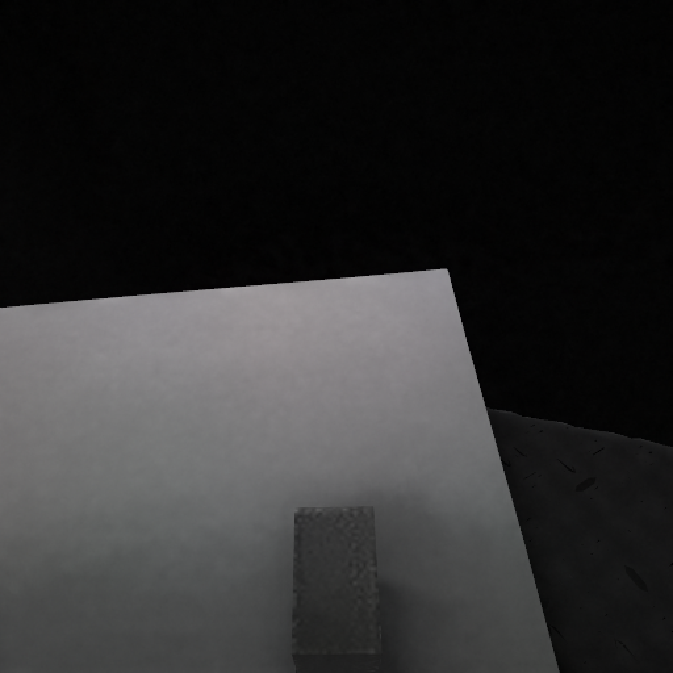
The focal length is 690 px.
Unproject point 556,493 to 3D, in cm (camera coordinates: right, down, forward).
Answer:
(4.5, 3.2, 14.0)

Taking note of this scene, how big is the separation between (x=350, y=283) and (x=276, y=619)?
0.081 metres

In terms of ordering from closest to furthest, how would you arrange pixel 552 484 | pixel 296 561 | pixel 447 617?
pixel 296 561, pixel 447 617, pixel 552 484

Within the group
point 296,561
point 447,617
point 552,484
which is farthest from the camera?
point 552,484

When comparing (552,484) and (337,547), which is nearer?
(337,547)

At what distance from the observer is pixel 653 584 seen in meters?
0.127

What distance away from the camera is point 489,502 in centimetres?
13.3

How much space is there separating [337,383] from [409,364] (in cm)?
1.7

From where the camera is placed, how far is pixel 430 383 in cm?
15.1

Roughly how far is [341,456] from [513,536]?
0.120 feet

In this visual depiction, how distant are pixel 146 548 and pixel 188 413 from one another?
0.030 m

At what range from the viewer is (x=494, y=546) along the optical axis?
128 millimetres

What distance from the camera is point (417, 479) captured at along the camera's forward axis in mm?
137

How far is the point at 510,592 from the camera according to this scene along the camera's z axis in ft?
0.403

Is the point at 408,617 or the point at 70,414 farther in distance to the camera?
the point at 70,414

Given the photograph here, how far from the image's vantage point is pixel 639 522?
135mm

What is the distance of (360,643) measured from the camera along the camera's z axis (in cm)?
9.3

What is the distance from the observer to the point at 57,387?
152 millimetres

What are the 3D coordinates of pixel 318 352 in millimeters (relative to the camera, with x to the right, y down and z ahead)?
(-4, 4, 156)

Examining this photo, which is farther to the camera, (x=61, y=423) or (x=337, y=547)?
(x=61, y=423)

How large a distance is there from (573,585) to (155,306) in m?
0.110

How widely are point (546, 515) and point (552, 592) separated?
1.5 cm

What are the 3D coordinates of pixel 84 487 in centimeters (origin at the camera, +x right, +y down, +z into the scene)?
(-5.0, 3.0, 13.7)
